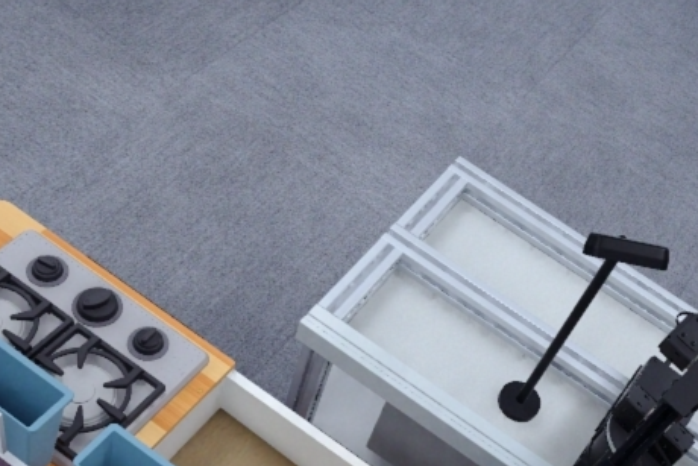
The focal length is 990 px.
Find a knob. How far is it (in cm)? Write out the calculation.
Position in the image: (103, 301)
Opposite edges: (75, 305), (117, 305)
Apparent size = 117 − 75 = 42 px
True size ≈ 4.8 cm
Distance from the camera = focal length × true size ÷ apparent size = 990 × 4.8 ÷ 42 = 113.1 cm
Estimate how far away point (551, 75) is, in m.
2.650
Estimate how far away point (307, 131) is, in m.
2.260
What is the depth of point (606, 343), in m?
1.491
